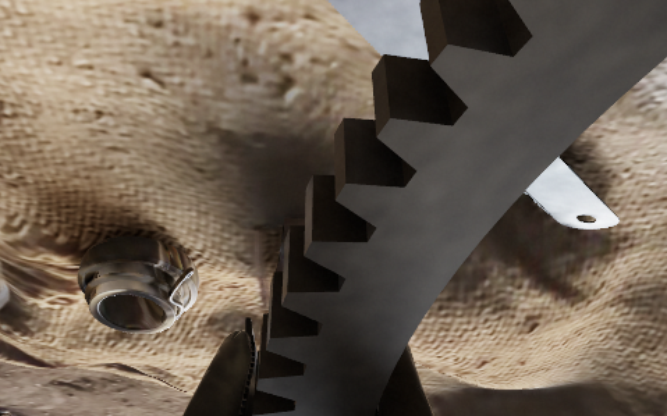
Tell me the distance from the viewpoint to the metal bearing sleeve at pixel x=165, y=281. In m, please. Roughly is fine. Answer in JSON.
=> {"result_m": 0.34}
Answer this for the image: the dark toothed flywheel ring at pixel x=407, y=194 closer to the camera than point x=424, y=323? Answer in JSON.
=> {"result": true}
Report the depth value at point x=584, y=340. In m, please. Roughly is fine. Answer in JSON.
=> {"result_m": 0.38}
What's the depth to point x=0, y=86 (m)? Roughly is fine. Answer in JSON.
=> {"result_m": 0.27}
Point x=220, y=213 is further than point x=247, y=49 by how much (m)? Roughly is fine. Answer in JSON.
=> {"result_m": 0.06}
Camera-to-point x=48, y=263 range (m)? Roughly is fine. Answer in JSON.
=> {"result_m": 0.36}
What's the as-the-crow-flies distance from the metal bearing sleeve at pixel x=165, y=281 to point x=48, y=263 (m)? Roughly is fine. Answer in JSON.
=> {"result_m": 0.06}
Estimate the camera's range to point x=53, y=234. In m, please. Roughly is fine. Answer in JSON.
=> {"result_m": 0.35}
